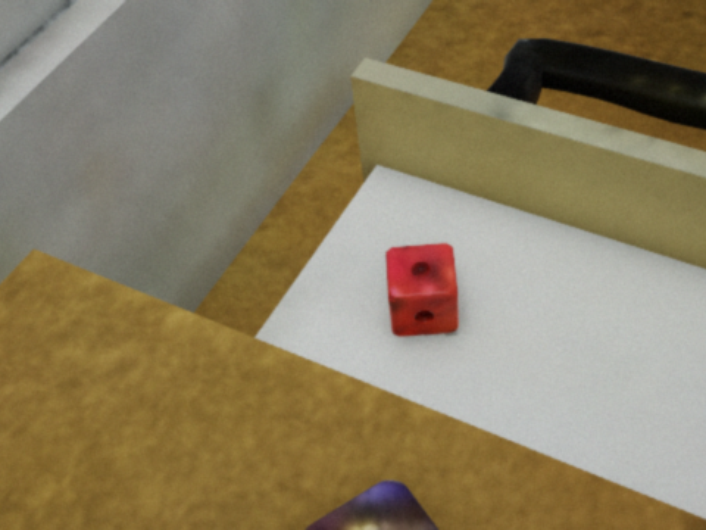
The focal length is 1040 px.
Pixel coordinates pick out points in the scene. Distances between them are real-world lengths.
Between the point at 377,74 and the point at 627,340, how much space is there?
0.190 metres

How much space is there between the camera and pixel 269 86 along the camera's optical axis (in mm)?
653

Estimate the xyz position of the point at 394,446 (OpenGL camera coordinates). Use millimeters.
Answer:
(14, -61, -352)

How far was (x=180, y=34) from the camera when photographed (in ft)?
1.761

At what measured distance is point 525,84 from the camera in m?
0.559

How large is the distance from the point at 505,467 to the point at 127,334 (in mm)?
147

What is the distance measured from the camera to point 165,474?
0.351 m

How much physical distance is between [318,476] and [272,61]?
358 millimetres

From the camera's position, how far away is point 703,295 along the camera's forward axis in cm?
52.2

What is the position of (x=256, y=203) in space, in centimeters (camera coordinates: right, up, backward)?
(-6.5, 4.1, -70.0)

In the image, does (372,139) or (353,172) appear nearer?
(372,139)

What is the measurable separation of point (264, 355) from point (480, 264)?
7.83 inches

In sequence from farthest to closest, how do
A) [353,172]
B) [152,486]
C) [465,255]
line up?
[353,172], [465,255], [152,486]

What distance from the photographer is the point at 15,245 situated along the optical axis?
18.63 inches

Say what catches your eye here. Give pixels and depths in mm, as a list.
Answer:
- red block (412, 281): 502 mm

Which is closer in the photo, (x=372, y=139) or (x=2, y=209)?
(x=2, y=209)

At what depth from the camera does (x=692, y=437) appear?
47.3 centimetres

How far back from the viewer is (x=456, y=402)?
49.6cm
